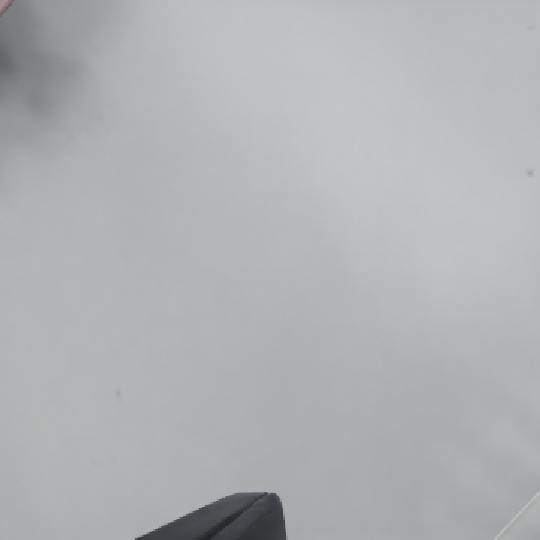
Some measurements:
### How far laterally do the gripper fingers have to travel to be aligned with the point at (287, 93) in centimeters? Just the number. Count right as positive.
-3.7

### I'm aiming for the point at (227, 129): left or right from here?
left

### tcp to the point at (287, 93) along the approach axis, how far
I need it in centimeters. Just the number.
14.8

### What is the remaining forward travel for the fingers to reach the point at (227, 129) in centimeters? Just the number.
14.2

